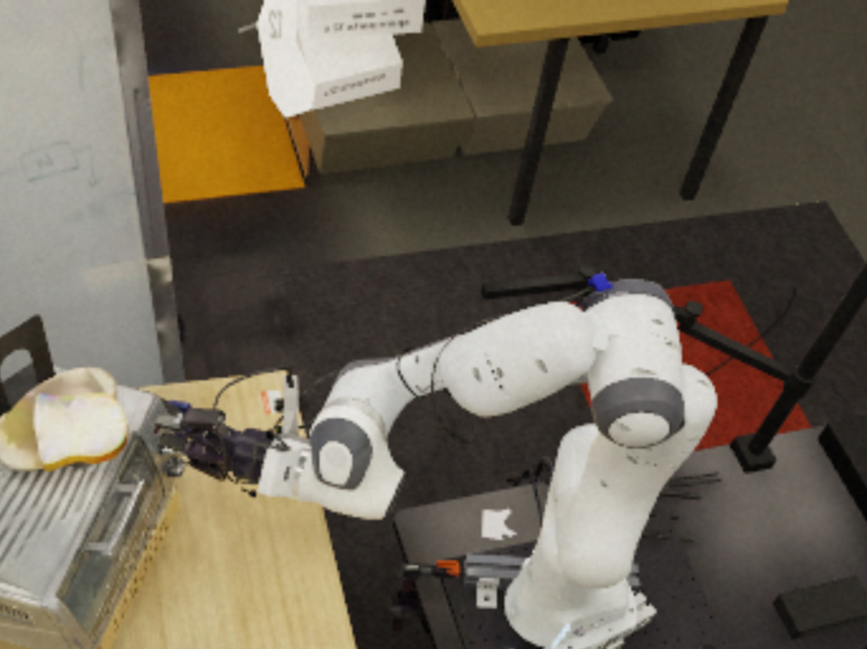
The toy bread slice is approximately 13 cm in width.
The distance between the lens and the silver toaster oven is 162 cm.
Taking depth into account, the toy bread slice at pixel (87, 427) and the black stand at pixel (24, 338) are 16 cm apart.
